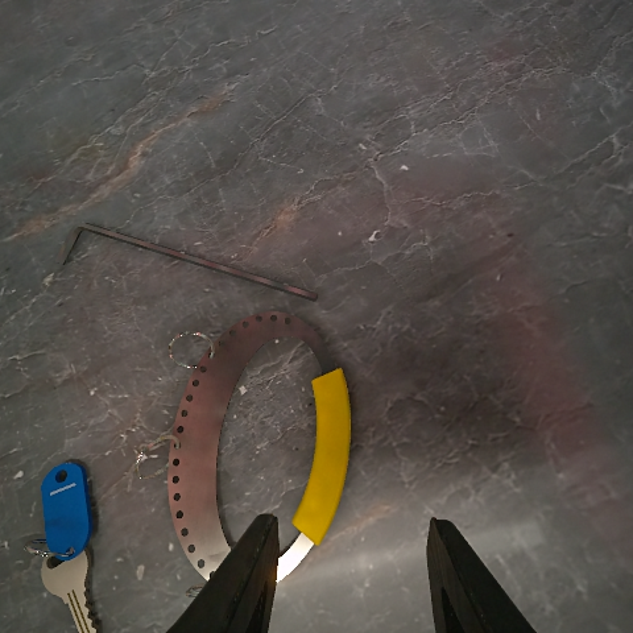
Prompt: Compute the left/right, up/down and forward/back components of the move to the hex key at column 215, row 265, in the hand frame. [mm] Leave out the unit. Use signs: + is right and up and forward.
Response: [-79, +52, +125]

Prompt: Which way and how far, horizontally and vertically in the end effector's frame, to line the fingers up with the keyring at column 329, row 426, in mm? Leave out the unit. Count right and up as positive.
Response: [-11, -20]

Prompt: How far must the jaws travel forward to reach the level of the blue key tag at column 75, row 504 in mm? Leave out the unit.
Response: 65

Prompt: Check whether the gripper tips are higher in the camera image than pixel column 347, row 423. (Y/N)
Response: N

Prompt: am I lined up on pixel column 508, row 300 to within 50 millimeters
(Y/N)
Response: N

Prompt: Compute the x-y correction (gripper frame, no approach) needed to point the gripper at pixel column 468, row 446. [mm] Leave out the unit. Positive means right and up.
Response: [+58, -28]

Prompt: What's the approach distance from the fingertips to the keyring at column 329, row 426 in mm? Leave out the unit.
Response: 74

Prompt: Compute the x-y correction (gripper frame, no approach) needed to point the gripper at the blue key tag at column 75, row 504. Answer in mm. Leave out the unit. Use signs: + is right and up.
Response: [-143, -62]

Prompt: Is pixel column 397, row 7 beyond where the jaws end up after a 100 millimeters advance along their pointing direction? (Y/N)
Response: Y

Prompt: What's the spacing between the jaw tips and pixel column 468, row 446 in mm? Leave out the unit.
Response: 96

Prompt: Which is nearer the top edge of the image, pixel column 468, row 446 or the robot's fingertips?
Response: pixel column 468, row 446

